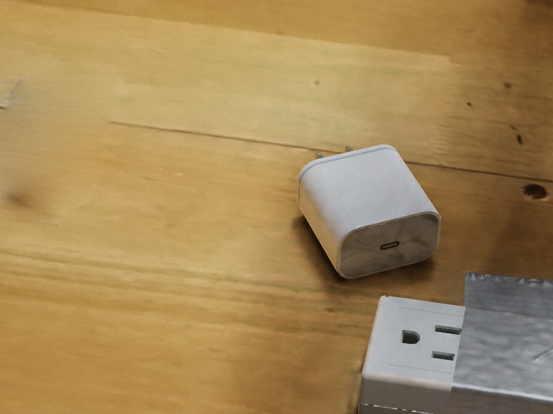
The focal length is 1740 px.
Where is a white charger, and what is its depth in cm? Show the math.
Pixel: (350, 203)
Endpoints: (336, 154), (401, 266)
Span in pixels = sqrt((401 - 336)**2 + (266 - 154)**2) = 129 px
Real span ~ 5.0 cm
Distance from the camera = focal length * real span / span in pixels = 1740 * 5.0 / 129 = 67.4 cm
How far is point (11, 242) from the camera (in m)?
0.668
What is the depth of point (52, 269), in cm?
65.7
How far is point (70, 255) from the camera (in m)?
0.663
